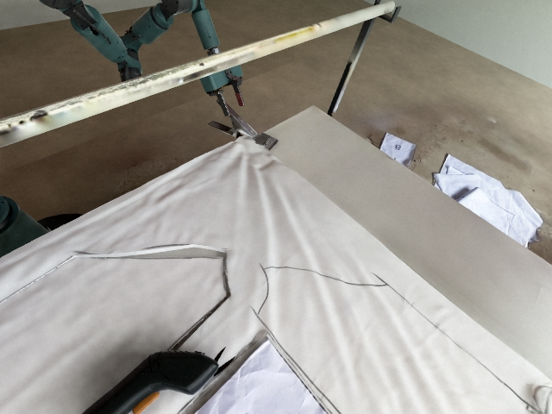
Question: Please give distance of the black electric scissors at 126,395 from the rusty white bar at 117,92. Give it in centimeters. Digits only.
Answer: 44.0

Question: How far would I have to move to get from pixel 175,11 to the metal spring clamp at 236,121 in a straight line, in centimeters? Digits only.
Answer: 30.6

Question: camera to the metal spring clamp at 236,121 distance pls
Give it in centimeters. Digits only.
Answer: 83.0

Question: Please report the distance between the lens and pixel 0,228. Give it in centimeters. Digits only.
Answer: 69.7

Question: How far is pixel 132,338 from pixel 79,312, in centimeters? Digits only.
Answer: 11.5

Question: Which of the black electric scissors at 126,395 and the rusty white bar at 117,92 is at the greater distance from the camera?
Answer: black electric scissors

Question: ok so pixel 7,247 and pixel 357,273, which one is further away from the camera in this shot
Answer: pixel 7,247

